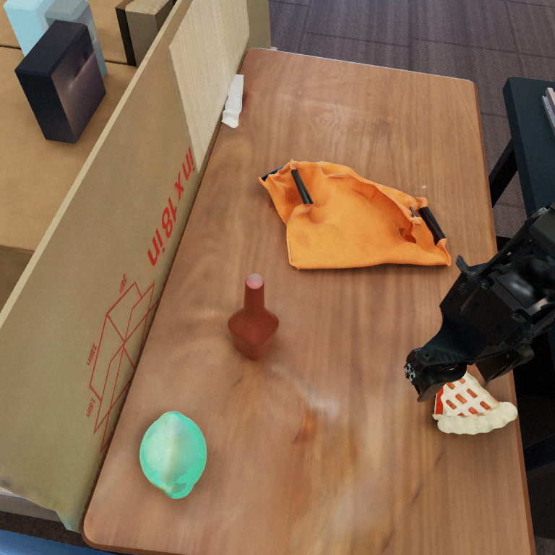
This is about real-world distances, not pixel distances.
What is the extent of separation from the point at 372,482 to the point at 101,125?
1.298ft

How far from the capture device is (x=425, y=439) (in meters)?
0.39

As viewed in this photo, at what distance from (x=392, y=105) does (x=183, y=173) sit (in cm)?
32.3

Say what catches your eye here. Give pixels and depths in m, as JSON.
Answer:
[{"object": "turquoise toy lemon", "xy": [178, 465], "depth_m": 0.322}, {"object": "orange cloth", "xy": [328, 204], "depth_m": 0.506}, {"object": "dark box", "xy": [59, 65], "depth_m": 0.373}, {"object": "reddish-brown toy bottle", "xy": [261, 321], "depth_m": 0.374}, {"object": "toy pie slice", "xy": [456, 415], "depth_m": 0.378}]

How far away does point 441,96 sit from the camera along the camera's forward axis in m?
0.65

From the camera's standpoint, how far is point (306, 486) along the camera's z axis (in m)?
0.36

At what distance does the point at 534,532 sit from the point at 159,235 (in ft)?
3.09

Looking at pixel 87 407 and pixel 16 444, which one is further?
pixel 87 407

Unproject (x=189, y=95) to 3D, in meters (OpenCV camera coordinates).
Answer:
(-0.091, -0.188, 0.477)

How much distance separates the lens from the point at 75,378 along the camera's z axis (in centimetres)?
31.8

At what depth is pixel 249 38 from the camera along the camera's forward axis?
0.72m

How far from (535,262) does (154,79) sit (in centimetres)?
32.6

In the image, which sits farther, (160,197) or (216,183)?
(216,183)

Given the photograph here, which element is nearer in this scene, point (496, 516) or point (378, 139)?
point (496, 516)

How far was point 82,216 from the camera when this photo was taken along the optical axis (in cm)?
30.7

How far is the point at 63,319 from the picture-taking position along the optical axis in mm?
297

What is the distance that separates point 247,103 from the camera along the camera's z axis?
0.62 meters

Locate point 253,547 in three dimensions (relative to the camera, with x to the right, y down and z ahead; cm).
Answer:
(-1.8, 19.6, 33.5)
